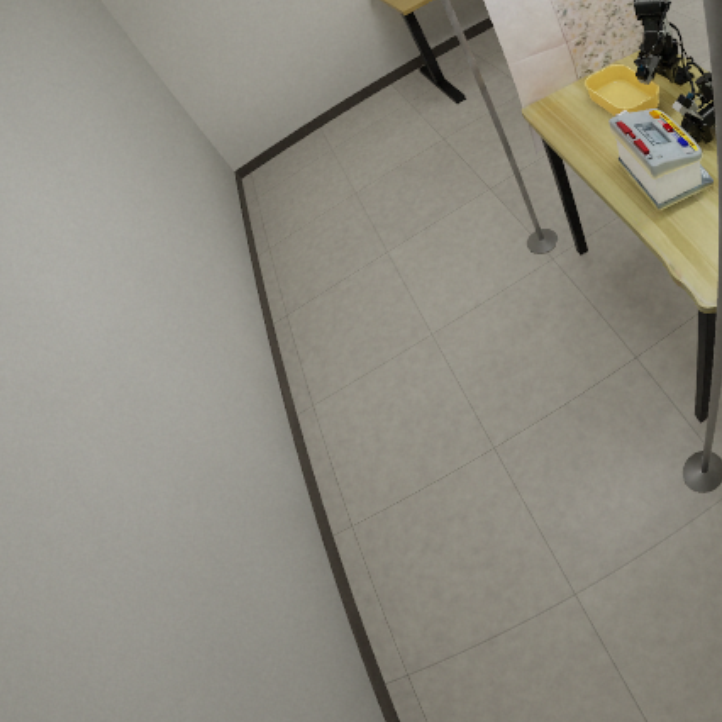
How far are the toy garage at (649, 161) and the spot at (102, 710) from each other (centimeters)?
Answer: 156.3 centimetres
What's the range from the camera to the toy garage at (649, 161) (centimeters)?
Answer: 108.8 centimetres
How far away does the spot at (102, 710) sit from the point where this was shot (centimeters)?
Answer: 77.0 centimetres
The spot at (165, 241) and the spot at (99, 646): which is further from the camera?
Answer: The spot at (165, 241)
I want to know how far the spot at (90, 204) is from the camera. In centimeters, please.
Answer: 166.7 centimetres
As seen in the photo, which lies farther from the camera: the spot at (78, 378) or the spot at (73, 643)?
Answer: The spot at (78, 378)
